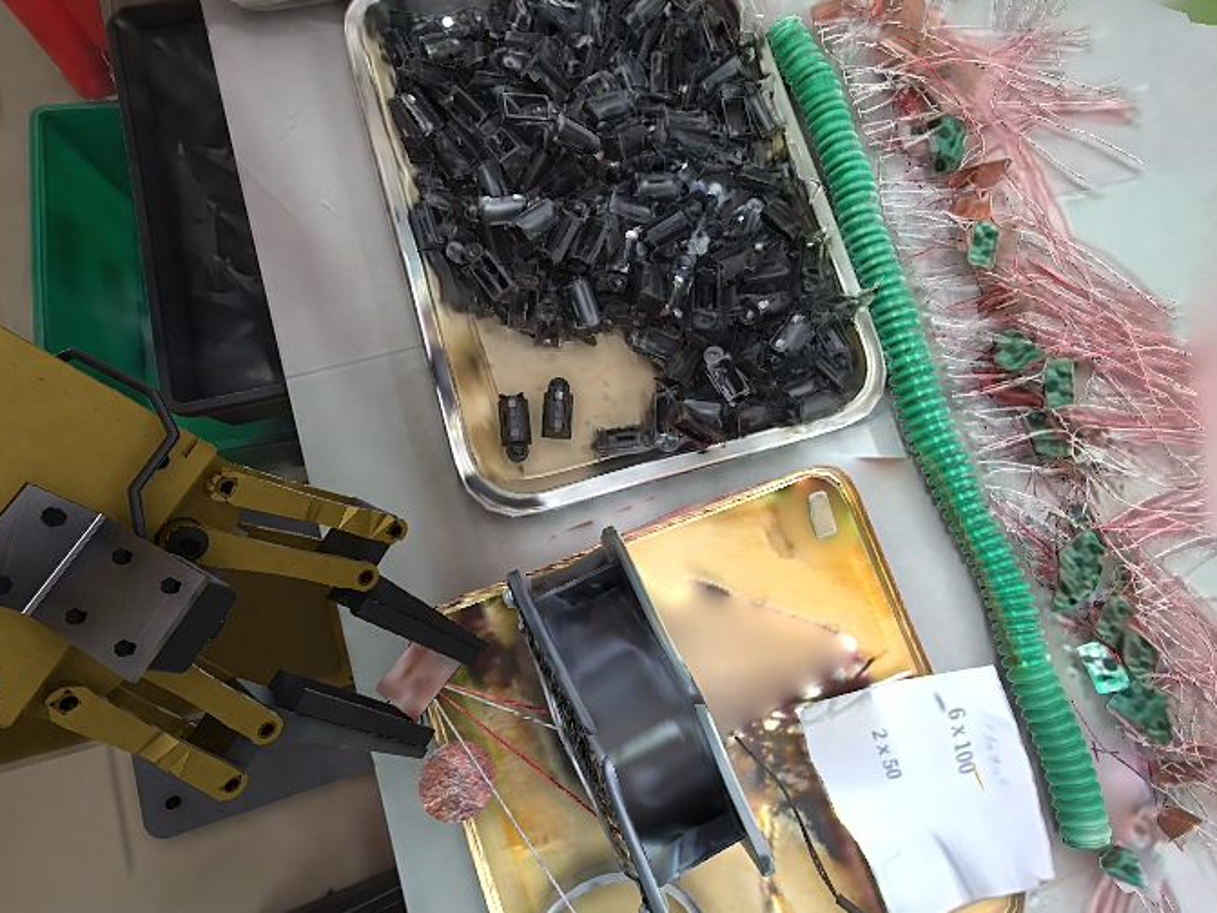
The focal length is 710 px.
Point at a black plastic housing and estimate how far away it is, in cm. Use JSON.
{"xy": [586, 262], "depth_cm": 39.0}
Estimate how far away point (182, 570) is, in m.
0.169
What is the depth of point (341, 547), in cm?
25.2
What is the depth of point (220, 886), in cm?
100.1
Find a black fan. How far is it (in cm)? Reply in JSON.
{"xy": [650, 766], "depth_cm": 22.1}
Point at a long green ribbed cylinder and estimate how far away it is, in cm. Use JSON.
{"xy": [827, 109], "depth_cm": 46.1}
